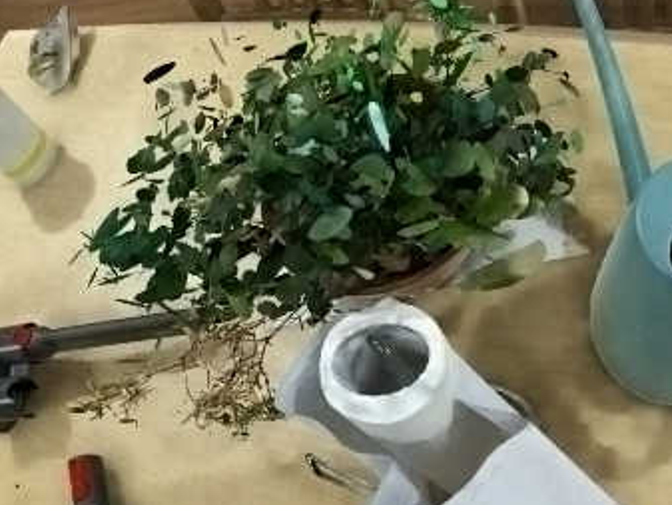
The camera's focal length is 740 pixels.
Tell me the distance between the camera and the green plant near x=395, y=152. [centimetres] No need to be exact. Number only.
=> 51
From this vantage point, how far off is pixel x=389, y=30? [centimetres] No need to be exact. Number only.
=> 67
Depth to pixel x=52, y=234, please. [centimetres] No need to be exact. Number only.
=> 84
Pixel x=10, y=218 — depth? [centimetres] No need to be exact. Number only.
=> 88
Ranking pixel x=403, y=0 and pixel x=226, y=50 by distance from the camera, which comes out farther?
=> pixel x=403, y=0
